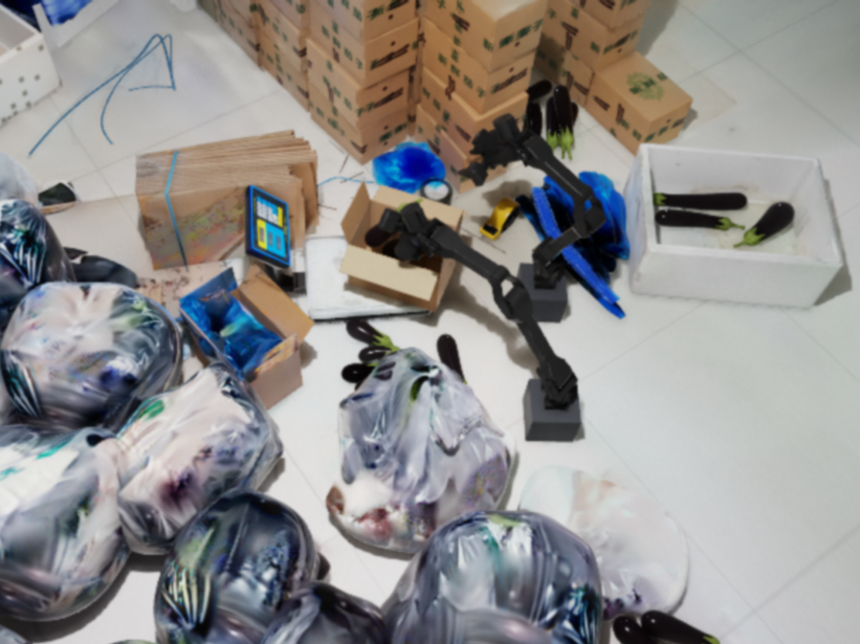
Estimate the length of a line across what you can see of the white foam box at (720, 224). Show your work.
True size ≈ 63.9 cm
Endpoints: (626, 217), (837, 234)
Size in pixels = √((837 − 626)² + (234 − 217)²) = 212 px
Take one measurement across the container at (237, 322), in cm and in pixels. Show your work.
True size ≈ 41.4 cm
Endpoints: (201, 286), (300, 385)
Size in pixels = √((300 − 201)² + (385 − 286)²) = 140 px
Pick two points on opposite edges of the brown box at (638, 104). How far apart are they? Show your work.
True size ≈ 36.8 cm
Endpoints: (600, 69), (674, 137)
Size in pixels = √((674 − 600)² + (137 − 69)²) = 100 px
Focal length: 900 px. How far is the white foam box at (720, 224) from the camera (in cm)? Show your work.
Depth = focal length × true size ÷ size in pixels = 900 × 63.9 ÷ 212 = 271.3 cm
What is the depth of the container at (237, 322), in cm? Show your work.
Depth = focal length × true size ÷ size in pixels = 900 × 41.4 ÷ 140 = 266.1 cm
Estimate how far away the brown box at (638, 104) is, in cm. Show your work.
Depth = focal length × true size ÷ size in pixels = 900 × 36.8 ÷ 100 = 331.2 cm
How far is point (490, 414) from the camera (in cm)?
269.4
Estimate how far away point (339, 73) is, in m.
2.941
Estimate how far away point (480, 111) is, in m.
2.836
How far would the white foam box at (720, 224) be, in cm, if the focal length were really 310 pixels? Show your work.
Depth = focal length × true size ÷ size in pixels = 310 × 63.9 ÷ 212 = 93.4 cm
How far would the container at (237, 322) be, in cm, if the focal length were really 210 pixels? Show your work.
Depth = focal length × true size ÷ size in pixels = 210 × 41.4 ÷ 140 = 62.1 cm
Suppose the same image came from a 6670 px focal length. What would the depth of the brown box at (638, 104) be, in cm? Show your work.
Depth = focal length × true size ÷ size in pixels = 6670 × 36.8 ÷ 100 = 2454.6 cm
